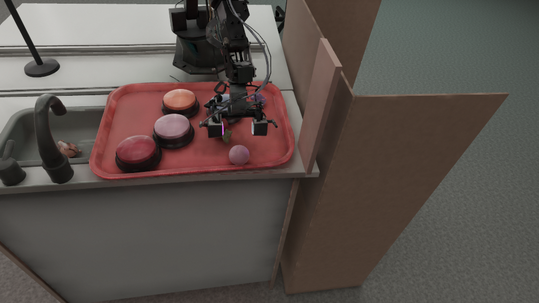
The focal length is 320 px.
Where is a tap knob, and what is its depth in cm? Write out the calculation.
Pixel: (9, 172)
Opposite edges: (4, 151), (16, 184)
Apparent span = sqrt((16 - 4)^2 + (184 - 151)^2) = 35 px
Physical span: about 6.4 cm
Distance from the camera = focal length * physical span / apparent span = 320 * 6.4 / 35 = 58.5 cm
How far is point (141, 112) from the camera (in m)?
0.74
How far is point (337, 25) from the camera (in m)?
1.02
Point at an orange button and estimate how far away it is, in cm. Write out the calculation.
Pixel: (189, 107)
Opposite edges: (162, 100), (199, 105)
Apparent span = sqrt((199 - 162)^2 + (105 - 100)^2) = 37 px
Physical span: about 8.5 cm
Distance from the camera = focal length * physical span / apparent span = 320 * 8.5 / 37 = 73.5 cm
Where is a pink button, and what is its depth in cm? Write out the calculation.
Pixel: (167, 136)
Opposite edges: (152, 131), (194, 131)
Apparent span = 194 - 152 = 42 px
Physical span: about 8.7 cm
Distance from the camera = focal length * physical span / apparent span = 320 * 8.7 / 42 = 66.3 cm
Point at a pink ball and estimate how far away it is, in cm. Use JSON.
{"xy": [241, 157], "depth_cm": 62.7}
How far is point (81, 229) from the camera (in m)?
0.73
